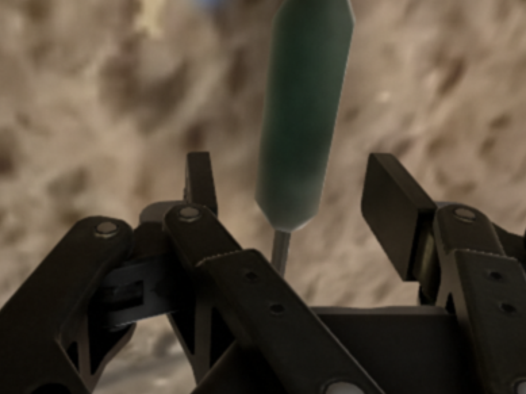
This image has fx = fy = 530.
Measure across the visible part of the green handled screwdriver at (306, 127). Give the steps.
Physical size ≈ 2.4 cm
Edge pixels: (262, 119), (333, 132)
Size in pixels = √((333 − 262)² + (132 − 119)²) = 72 px
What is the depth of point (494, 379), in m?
0.07
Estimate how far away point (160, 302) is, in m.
0.12
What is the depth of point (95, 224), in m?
0.12
